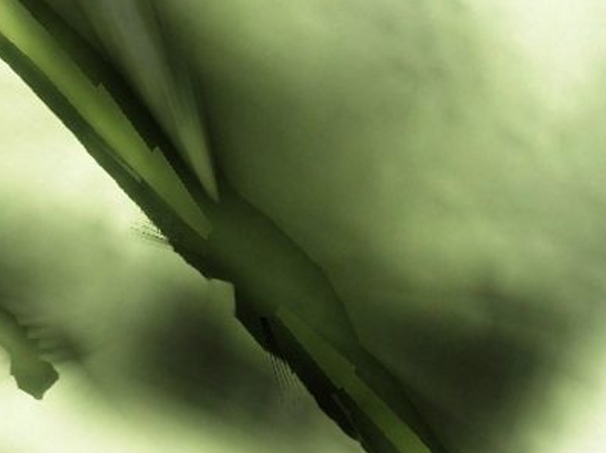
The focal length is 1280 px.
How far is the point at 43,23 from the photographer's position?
0.043 m

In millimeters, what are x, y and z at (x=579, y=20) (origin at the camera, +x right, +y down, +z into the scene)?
(9, -7, 44)

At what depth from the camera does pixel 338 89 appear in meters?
0.041

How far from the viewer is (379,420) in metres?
0.042

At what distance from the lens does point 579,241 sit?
4.2 centimetres

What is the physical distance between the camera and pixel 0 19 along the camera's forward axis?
0.144 ft

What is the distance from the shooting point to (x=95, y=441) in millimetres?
41

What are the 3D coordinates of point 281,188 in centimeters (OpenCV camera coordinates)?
(-0.1, -0.1, 4.1)

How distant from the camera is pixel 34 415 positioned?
0.137ft

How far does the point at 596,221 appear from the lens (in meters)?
0.042

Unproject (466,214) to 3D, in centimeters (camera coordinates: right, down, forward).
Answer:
(0.5, 0.0, 4.1)

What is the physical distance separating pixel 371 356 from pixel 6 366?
0.47 inches

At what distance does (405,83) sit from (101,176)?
0.035 ft

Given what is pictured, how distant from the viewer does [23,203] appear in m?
0.041
